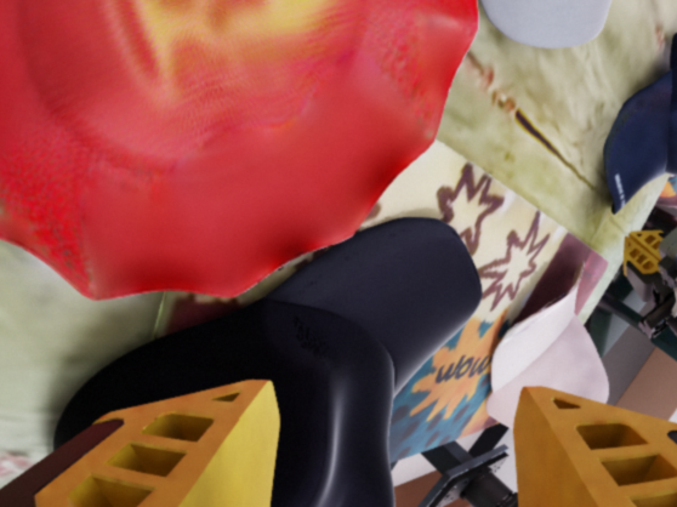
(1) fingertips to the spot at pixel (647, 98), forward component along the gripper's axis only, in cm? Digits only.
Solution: 35.0
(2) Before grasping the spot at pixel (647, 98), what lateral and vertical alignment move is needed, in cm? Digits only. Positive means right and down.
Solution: 23.8, -3.2
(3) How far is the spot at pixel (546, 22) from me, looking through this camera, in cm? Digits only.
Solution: 22.1
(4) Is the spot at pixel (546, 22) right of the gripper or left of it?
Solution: right
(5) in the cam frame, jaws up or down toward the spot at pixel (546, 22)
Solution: up
